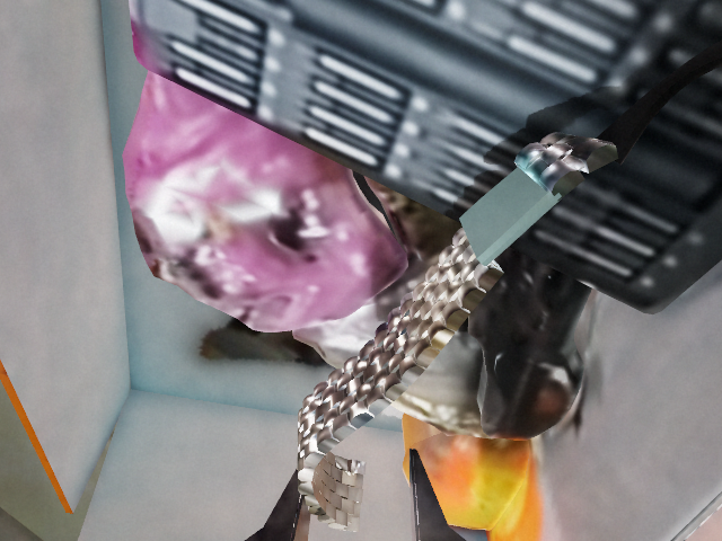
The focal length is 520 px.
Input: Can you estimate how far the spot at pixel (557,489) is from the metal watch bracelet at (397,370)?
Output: about 108 millimetres
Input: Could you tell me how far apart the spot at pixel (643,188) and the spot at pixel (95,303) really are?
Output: about 180 millimetres
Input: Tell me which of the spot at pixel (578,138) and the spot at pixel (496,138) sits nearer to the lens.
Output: the spot at pixel (578,138)
